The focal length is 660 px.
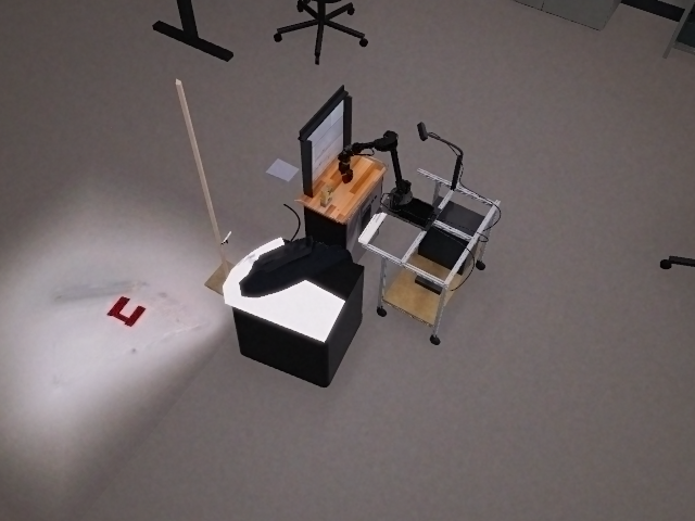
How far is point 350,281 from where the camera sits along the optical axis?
113.12 inches

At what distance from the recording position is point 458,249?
3130mm

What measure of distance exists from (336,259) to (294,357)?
479 mm

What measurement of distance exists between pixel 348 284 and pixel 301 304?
222mm

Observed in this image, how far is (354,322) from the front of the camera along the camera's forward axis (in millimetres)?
3153

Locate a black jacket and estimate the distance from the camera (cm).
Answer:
(276, 274), 285.2 cm

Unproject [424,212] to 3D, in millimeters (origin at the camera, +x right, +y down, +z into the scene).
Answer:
(340, -214, 2946)

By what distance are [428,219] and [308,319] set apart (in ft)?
2.284

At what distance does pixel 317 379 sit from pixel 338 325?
1.216 ft

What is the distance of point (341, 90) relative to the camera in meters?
2.928

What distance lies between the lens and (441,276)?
327.5 cm

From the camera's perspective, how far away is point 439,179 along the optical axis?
10.400ft

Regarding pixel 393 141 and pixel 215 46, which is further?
pixel 215 46

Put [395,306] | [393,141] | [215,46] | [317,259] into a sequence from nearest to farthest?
[393,141] → [317,259] → [395,306] → [215,46]

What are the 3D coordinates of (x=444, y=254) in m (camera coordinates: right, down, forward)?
(0.472, -0.029, 3.222)

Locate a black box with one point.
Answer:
[266, 331]

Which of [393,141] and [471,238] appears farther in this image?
[471,238]

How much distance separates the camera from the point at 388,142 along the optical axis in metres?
2.720

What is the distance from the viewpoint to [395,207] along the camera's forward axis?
2.963 metres
